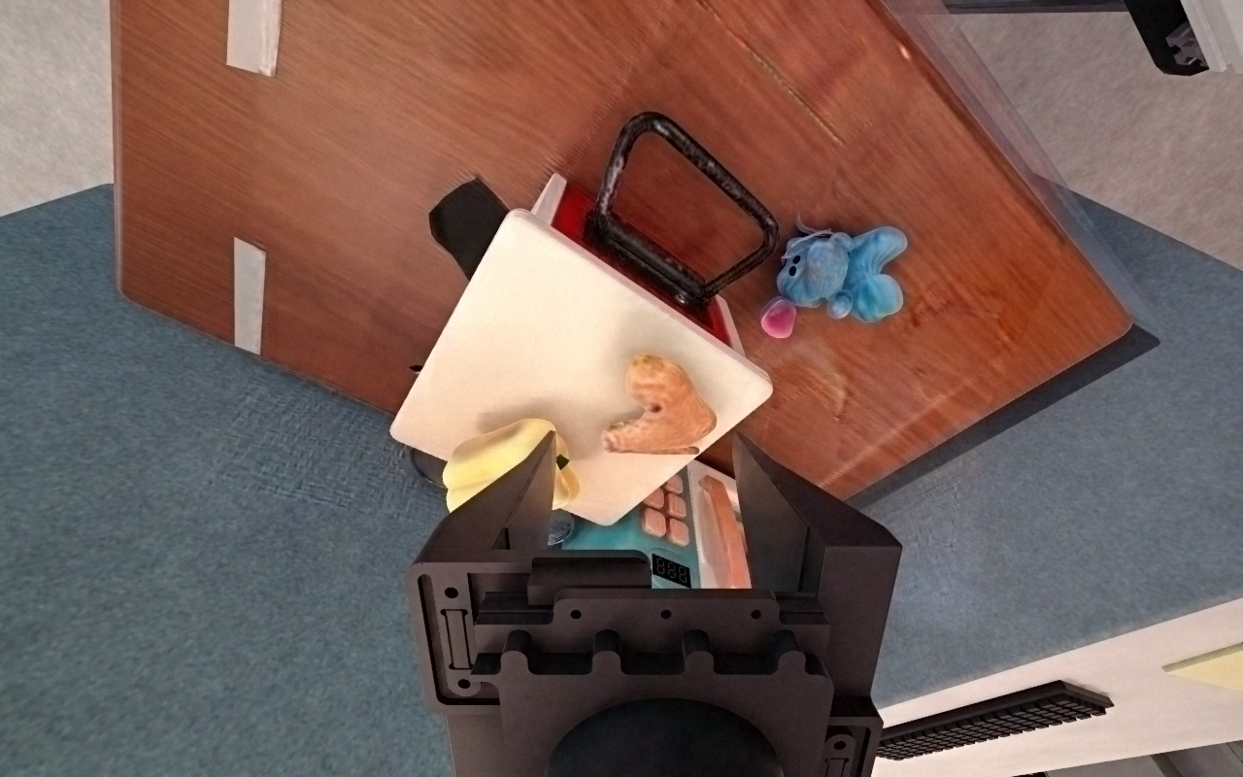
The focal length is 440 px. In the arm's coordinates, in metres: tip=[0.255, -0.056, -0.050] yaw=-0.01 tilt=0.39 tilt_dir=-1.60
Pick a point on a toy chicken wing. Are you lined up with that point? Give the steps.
Toy chicken wing: at (671, 429)
Spot straight below the gripper: (642, 388)
Error right in the picture ≈ 0.013 m
Error up in the picture ≈ -0.006 m
Picture right, in the arm's axes = (cos(yaw), sin(yaw)) = (cos(-0.01), sin(-0.01)) = (1.000, -0.010)
Picture up, in the arm's axes = (-sin(yaw), cos(yaw)) = (0.010, 1.000)
Move = error right × picture right + error up × picture up = 0.013 × (1.000, -0.010) + (-0.006) × (0.010, 1.000) = (0.013, -0.006) m
Target = tip + move = (0.255, -0.056) + (0.013, -0.006) = (0.268, -0.062) m
Length of the move = √(0.013² + (-0.006)²) = 0.014 m
Lined up (within 0.02 m)? 0.014 < 0.02, so yes
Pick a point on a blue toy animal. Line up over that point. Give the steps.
Blue toy animal: at (844, 269)
Spot straight below the gripper: (642, 388)
Error right in the picture ≈ 0.108 m
Error up in the picture ≈ 0.038 m
Picture right, in the arm's axes = (cos(yaw), sin(yaw)) = (cos(-0.01), sin(-0.01)) = (1.000, -0.010)
Picture up, in the arm's axes = (-sin(yaw), cos(yaw)) = (0.010, 1.000)
Move = error right × picture right + error up × picture up = 0.108 × (1.000, -0.010) + 0.038 × (0.010, 1.000) = (0.108, 0.037) m
Target = tip + move = (0.255, -0.056) + (0.108, 0.037) = (0.363, -0.019) m
Length of the move = √(0.108² + 0.037²) = 0.114 m
Lined up before moving (within 0.02 m)? 0.114 ≥ 0.02, so no
